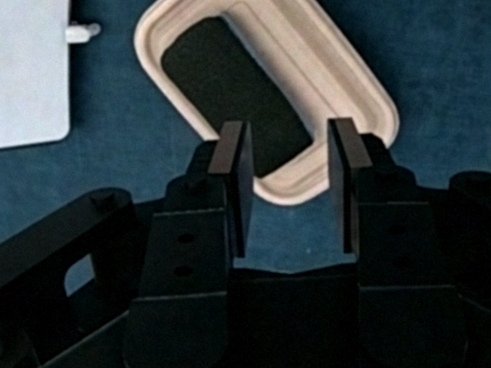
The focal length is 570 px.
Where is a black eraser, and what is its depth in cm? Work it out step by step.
Pixel: (196, 68)
Opposite edges: (186, 29), (288, 162)
Size in pixels = sqrt((288 - 186)^2 + (162 - 29)^2) = 168 px
Actual size ≈ 11.3 cm
Depth = focal length * actual size / size in pixels = 570 * 11.3 / 168 = 38.3 cm
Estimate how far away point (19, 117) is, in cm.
41.9
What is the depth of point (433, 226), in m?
0.085
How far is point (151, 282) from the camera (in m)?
0.073
